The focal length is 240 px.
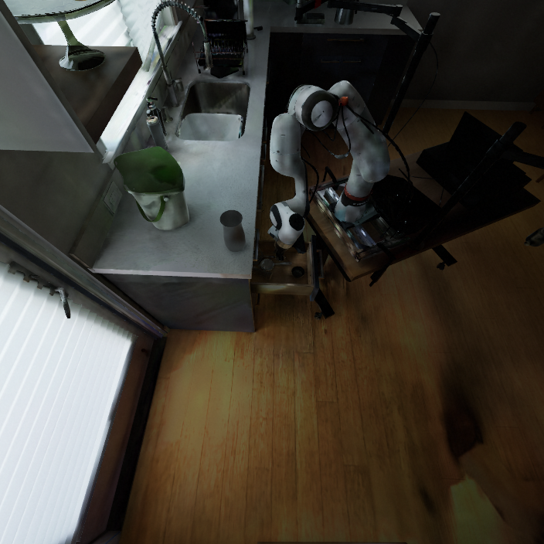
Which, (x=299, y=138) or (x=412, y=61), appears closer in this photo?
(x=299, y=138)

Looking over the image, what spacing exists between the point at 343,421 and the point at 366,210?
125.3 centimetres

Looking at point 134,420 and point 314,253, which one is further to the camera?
point 134,420

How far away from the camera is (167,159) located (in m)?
0.928

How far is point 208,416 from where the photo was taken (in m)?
1.477

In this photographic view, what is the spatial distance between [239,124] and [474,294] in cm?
215.1

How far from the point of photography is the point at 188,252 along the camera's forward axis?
0.983m

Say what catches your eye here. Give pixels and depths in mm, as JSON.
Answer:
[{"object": "dish rack", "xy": [225, 64], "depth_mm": 1677}, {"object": "bin", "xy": [148, 178], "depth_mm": 860}]

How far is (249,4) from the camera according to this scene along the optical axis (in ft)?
6.046

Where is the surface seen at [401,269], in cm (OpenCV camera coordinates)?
(106.4, -1.8, 205.2)

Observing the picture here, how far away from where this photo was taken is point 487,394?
1603 millimetres

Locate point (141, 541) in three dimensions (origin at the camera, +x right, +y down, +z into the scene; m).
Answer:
(-0.669, 1.380, 1.192)

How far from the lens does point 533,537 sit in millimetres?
1273

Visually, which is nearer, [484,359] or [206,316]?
[206,316]

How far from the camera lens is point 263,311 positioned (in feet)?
6.000

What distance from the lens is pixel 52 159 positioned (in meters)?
0.772

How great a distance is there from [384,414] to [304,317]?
778mm

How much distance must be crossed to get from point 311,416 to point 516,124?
62.86 inches
